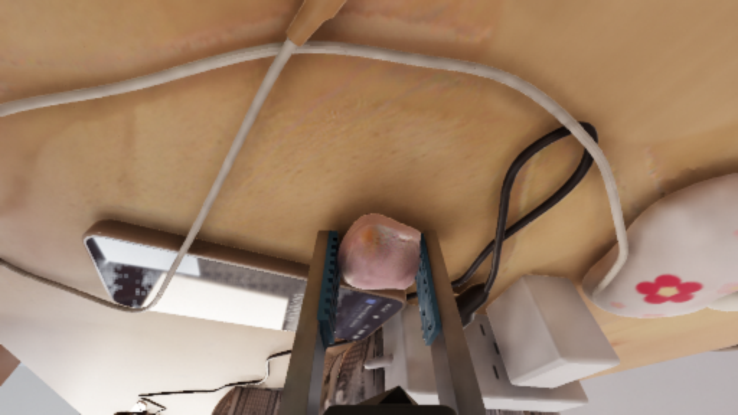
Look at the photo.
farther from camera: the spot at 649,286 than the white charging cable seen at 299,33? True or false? true
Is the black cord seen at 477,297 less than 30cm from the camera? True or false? true
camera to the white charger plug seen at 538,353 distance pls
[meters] Estimated at 0.136m.
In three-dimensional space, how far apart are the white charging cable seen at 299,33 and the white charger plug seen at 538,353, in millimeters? Straight line: 174mm.
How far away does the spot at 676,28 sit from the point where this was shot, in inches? Maybe 2.7in.
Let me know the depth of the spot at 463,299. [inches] The spot at 463,299 sits about 6.2in away.
